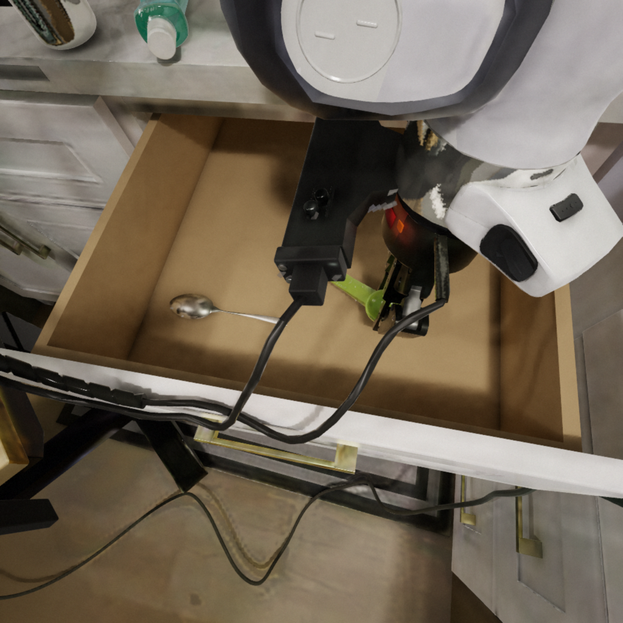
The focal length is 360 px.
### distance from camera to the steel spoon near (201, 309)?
44.7cm

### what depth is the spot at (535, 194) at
17.7cm

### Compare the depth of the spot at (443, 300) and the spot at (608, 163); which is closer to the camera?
the spot at (443, 300)

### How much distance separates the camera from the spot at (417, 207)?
20.7cm

